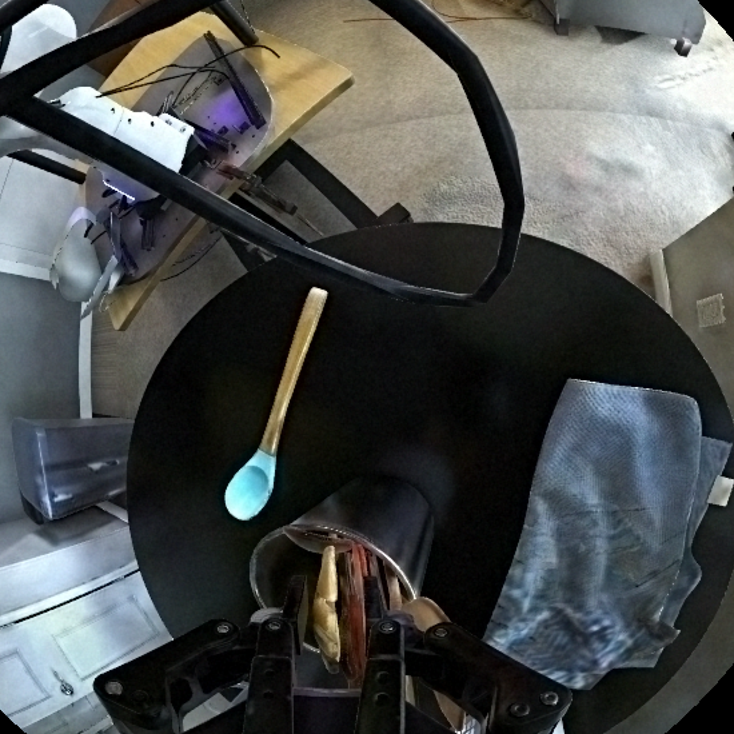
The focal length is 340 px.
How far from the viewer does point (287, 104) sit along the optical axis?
45.0cm

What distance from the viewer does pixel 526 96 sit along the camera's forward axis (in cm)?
97.5

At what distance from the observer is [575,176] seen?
943mm

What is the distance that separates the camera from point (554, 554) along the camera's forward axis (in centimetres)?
30.4

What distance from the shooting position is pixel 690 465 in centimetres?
25.5

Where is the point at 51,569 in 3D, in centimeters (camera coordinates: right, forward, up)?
(-145.2, 91.2, -98.7)

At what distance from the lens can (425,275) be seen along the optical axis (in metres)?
0.365

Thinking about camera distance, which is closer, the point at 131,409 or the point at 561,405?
the point at 561,405

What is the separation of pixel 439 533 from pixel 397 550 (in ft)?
0.484

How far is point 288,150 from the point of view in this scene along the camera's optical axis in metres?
1.146

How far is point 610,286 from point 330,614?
1.265ft

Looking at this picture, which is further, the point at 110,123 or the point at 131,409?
the point at 131,409

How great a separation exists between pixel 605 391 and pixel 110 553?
2110 millimetres

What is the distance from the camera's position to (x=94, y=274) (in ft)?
1.732

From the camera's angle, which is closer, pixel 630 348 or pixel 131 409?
pixel 630 348

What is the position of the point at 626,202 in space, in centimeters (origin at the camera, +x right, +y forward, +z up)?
(94.8, 88.7, 57.3)

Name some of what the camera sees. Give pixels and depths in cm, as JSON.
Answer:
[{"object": "grey blue cloth", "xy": [639, 529], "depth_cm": 27.0}, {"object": "light wooden utensil", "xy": [328, 559], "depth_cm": 13.6}, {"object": "blue spoon", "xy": [251, 483], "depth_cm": 41.9}, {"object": "grey bin", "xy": [82, 469], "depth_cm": 104.7}]

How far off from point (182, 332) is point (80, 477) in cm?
119.5
